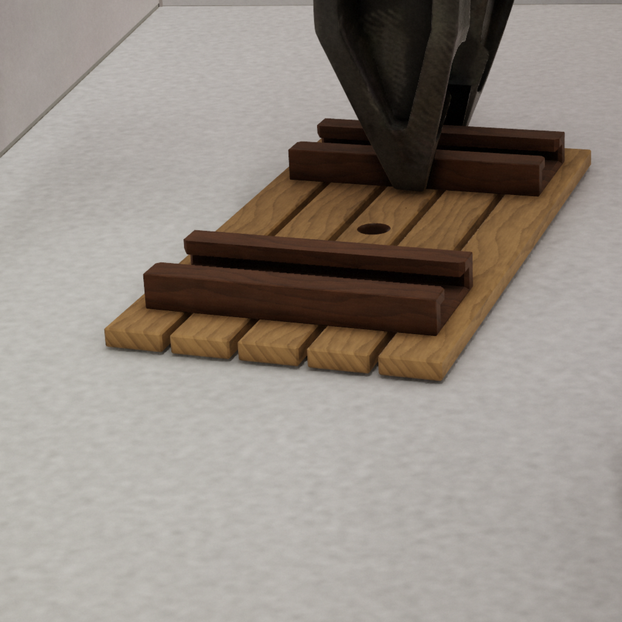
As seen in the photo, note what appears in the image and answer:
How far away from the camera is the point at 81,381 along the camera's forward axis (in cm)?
52.0

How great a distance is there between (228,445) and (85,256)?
151 mm

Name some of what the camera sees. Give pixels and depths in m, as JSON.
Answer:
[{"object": "slatted board", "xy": [346, 273], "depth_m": 0.560}]

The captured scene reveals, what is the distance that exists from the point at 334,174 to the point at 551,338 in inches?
5.51

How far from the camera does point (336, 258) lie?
55.5 cm

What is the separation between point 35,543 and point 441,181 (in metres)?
0.245

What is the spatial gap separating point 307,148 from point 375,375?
15.4 centimetres

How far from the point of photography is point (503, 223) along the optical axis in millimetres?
602

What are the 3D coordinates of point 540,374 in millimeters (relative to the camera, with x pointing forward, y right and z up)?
(511, 62, -17)

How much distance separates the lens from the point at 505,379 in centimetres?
50.9

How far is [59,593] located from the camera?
1.364 ft

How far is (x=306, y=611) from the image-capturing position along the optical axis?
1.325ft

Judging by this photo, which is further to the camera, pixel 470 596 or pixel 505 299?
pixel 505 299

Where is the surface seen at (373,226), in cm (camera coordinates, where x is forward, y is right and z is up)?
(60.8, 2.0, 2.7)

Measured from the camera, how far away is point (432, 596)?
407mm

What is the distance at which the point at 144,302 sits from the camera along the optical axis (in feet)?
1.819

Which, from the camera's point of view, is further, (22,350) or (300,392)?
(22,350)

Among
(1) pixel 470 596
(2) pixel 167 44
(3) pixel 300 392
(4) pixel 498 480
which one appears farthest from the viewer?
(2) pixel 167 44
